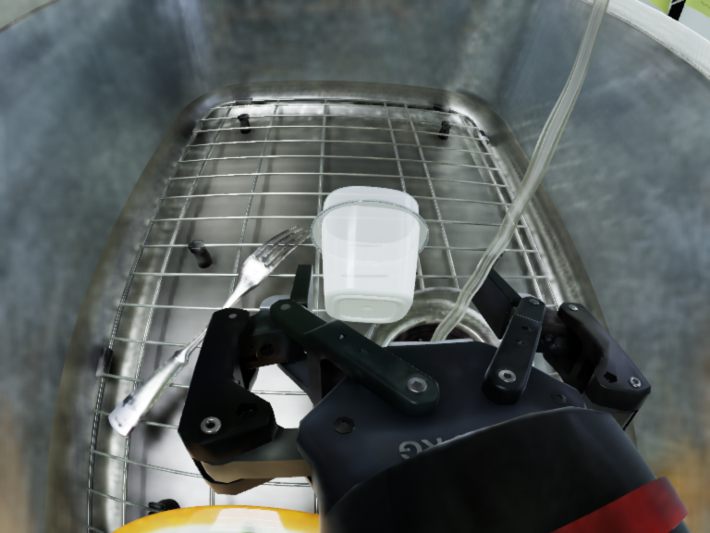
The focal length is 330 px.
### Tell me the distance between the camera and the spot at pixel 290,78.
The distance from the camera to the spot at pixel 290,78 is 357 millimeters.

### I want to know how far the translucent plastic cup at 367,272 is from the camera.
The depth of the translucent plastic cup at 367,272 is 166 millimeters.

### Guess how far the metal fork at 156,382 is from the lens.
The depth of the metal fork at 156,382 is 163 millimeters.

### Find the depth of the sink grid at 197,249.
The distance from the camera to the sink grid at 197,249 comes out to 227 millimeters.

